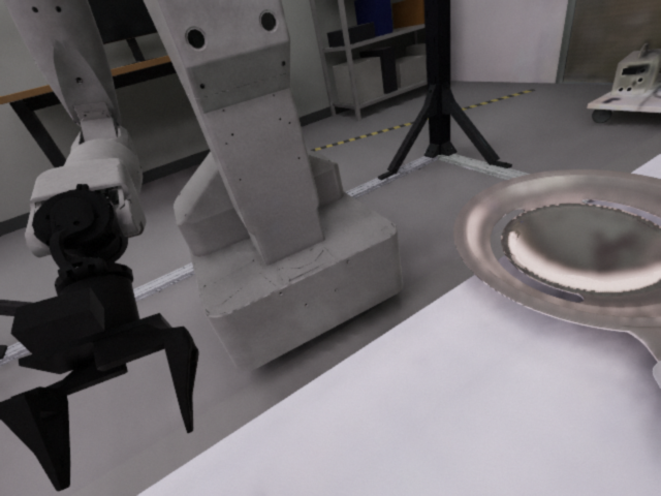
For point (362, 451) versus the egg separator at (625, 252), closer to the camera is point (362, 451).
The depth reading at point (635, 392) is 3 inches.
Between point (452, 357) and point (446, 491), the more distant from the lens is point (452, 357).
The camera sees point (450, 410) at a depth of 3 inches.
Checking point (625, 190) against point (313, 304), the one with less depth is point (625, 190).
